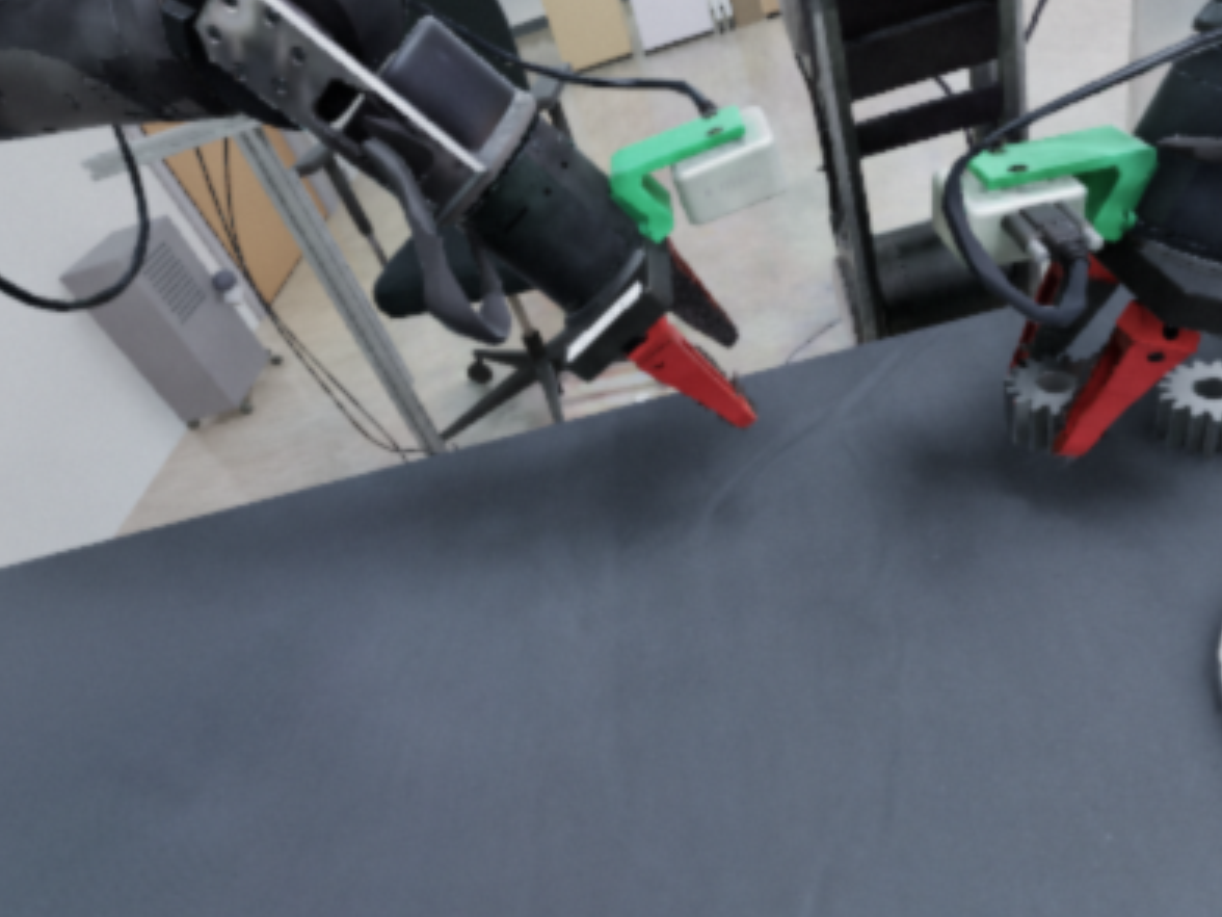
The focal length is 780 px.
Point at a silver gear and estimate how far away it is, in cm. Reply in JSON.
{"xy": [1042, 388], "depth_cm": 35.3}
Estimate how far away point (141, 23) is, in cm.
25.8
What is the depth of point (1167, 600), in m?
0.311
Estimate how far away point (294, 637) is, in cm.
43.9
